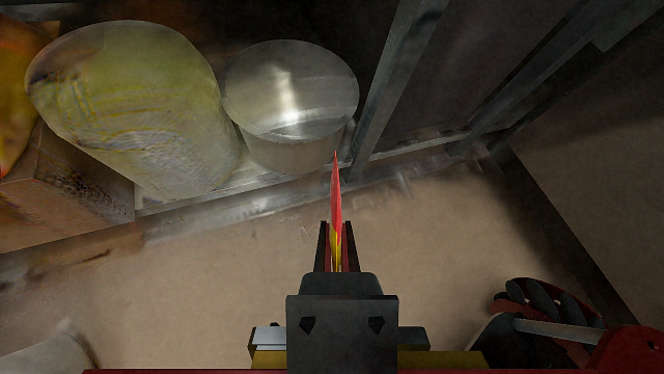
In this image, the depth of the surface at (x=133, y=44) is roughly 29.6 cm.
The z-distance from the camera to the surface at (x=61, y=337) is 44.0 cm.
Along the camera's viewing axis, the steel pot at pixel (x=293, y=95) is 38.6 cm out.
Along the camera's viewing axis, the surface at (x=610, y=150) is 40.6 cm out.
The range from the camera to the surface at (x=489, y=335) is 41.1 cm.
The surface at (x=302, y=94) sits 38.9 cm from the camera.
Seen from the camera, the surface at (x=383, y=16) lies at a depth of 39.8 cm.
